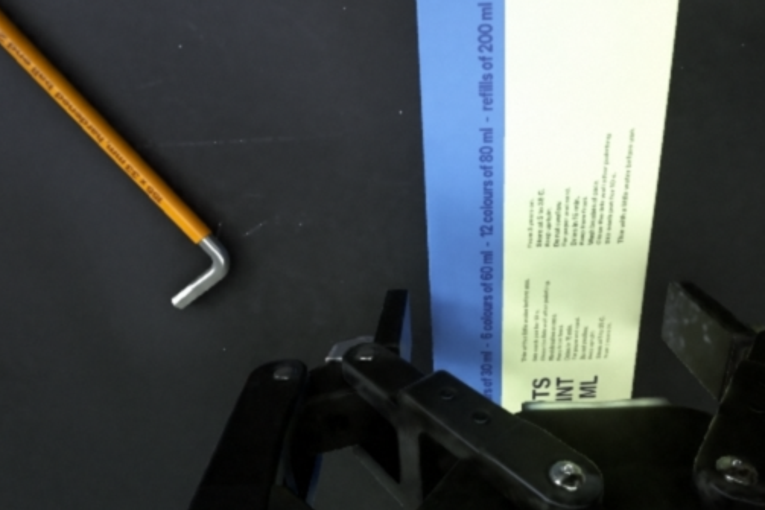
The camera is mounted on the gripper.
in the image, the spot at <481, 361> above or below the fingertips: Below.
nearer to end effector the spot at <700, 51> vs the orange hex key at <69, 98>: The spot at <700, 51>.
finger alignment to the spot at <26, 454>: Left 0.235 m / down 0.098 m.
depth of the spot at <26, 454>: 0.232 m.
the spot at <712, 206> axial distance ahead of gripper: 0.031 m.
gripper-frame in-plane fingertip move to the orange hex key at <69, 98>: Left 0.164 m / up 0.067 m.
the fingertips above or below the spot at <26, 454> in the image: Above.
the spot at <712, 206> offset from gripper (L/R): Right 0.079 m.
